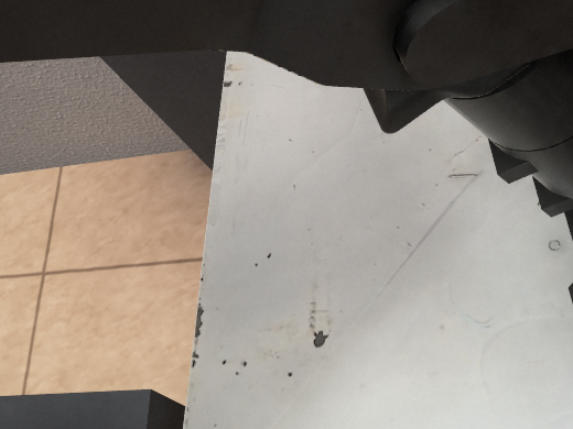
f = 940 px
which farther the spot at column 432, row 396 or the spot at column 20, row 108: The spot at column 20, row 108
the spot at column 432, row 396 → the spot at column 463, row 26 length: 285mm
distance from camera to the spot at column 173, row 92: 863mm
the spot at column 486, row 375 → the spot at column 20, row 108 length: 1066mm
